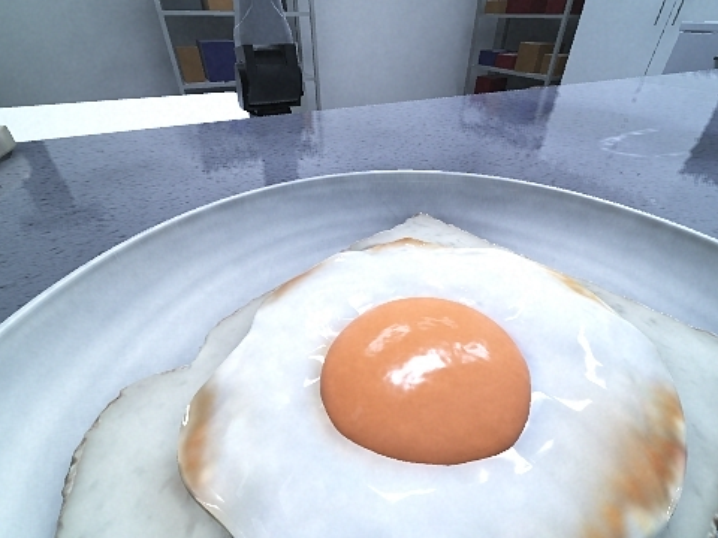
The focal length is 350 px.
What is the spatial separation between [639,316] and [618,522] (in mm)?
61

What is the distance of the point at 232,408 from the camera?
0.210ft

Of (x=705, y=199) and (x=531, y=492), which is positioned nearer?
(x=531, y=492)

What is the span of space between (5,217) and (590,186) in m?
0.324

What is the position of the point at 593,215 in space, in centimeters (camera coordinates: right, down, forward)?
(8.7, -2.0, 12.6)

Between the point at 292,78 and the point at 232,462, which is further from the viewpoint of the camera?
the point at 292,78

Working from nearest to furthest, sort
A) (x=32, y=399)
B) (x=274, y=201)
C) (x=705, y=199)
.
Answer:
1. (x=32, y=399)
2. (x=274, y=201)
3. (x=705, y=199)

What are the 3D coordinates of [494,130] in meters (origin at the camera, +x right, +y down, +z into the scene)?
(0.123, -0.126, 0.311)

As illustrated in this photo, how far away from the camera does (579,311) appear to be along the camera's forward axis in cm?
7.9

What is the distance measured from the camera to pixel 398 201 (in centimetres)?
15.0

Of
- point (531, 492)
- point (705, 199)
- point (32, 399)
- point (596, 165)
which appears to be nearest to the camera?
point (531, 492)

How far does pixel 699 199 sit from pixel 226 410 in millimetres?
263

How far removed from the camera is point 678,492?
0.173 ft

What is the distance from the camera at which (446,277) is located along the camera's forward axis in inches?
3.53

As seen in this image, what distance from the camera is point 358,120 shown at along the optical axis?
1.121 ft

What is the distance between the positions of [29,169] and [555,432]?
12.63 inches

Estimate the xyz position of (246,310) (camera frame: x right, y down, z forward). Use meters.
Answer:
(-0.030, 0.011, 0.093)

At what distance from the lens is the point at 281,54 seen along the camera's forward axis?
45.0 centimetres

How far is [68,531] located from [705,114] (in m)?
0.561

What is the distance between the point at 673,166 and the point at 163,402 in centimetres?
32.3

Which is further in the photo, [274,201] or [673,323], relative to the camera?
[274,201]

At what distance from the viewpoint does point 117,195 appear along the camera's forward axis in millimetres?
202

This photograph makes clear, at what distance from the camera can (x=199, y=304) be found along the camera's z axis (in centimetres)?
11.1
